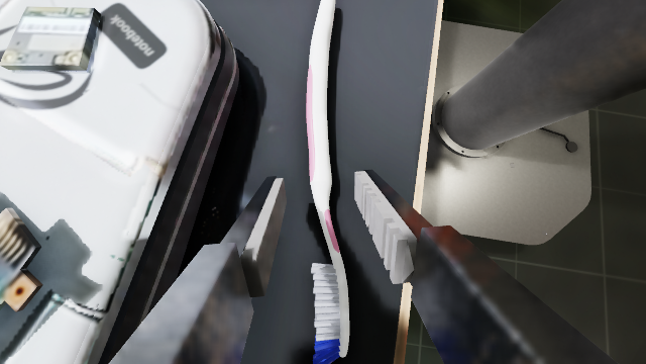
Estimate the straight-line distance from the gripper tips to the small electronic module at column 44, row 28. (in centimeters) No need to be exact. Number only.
12
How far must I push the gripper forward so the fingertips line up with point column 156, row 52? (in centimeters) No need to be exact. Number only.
2
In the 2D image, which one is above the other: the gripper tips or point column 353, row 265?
the gripper tips
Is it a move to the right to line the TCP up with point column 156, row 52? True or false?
false
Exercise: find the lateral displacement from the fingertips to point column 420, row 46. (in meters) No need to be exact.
right 0.06
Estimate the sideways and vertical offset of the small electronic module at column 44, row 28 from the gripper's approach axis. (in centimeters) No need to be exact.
left 11 and up 6
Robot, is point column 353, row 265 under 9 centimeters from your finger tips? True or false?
true
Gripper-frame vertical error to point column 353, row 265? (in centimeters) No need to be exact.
down 5
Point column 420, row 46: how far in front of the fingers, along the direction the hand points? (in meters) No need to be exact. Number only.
0.07
